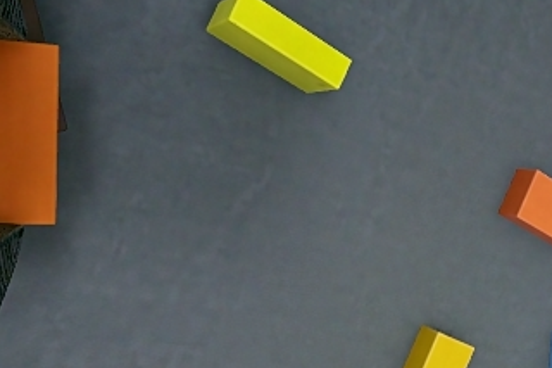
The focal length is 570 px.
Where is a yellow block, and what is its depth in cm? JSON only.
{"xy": [306, 61], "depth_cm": 24.0}
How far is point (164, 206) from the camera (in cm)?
25.7
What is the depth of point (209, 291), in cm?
27.0
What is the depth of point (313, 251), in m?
0.287
